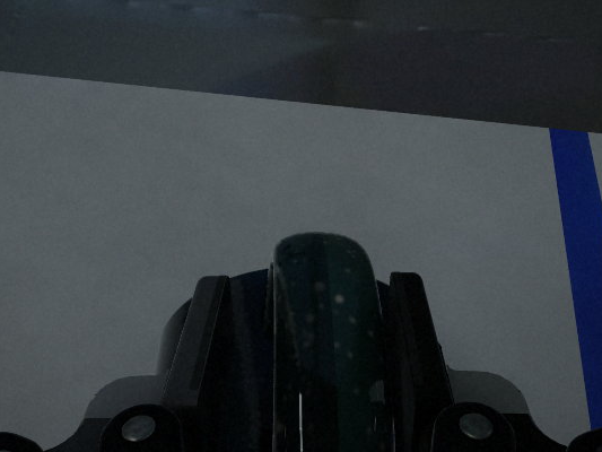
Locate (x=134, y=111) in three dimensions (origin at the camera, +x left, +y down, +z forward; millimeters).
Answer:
(107, -74, 392)

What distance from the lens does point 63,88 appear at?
0.410 meters

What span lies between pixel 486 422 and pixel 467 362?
188mm

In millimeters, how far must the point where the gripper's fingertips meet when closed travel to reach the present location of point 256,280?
49

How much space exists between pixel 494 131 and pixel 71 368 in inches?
10.75

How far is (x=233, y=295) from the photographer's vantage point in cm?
18.0

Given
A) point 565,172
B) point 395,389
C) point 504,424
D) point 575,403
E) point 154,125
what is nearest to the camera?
point 504,424

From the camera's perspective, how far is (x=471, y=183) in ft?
1.124

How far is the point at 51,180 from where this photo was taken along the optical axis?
351mm

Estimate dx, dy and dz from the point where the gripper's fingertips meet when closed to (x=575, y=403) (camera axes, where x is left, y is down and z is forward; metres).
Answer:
(-0.114, 0.057, 0.118)

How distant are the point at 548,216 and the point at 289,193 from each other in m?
0.142

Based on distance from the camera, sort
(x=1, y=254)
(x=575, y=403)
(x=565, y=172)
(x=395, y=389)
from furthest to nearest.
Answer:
(x=565, y=172), (x=1, y=254), (x=575, y=403), (x=395, y=389)

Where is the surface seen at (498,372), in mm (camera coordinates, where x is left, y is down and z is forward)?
(-87, 64, 263)

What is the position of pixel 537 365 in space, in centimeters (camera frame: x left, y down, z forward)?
(-10.5, 6.2, 26.5)

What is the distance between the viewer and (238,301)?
0.178 metres

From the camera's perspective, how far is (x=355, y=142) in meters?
0.368

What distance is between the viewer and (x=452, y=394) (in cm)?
10.0

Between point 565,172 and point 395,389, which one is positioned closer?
point 395,389

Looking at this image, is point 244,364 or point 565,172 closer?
point 244,364

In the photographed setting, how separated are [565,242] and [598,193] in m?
0.046

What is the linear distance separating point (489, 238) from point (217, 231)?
0.144 m

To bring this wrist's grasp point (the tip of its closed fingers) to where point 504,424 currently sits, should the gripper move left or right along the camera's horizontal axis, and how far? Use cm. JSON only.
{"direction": "right", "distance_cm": 2.8}

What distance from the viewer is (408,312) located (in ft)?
0.376

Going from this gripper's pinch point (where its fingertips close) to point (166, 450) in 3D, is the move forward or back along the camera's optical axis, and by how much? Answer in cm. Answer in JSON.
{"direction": "back", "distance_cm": 4.8}

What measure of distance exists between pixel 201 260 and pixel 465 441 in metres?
0.236

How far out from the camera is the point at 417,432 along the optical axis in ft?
0.327

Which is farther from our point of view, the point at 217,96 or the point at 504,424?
the point at 217,96
